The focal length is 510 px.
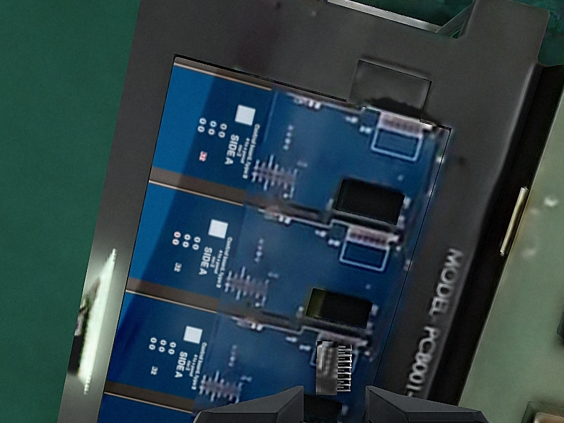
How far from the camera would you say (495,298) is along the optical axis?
17.8cm

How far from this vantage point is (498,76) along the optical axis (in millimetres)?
183

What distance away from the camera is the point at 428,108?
0.187 meters

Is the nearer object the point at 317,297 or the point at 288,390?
the point at 288,390

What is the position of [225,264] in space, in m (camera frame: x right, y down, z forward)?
(-0.022, 0.021, 0.204)

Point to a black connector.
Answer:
(328, 370)

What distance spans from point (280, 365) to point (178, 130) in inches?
4.06

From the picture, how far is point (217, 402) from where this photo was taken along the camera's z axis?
21.7 cm

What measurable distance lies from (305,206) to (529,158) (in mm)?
84

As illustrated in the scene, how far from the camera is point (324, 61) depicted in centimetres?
18.6

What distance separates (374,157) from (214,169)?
6.2 cm

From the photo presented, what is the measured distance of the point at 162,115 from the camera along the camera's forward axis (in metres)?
0.196

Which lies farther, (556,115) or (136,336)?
(136,336)

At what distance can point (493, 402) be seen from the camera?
18.6 cm

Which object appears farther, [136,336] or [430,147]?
[136,336]

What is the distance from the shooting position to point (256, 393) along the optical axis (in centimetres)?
21.5

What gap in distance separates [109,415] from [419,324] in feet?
0.440

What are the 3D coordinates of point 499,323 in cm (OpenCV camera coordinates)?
(7.9, 4.1, 18.0)
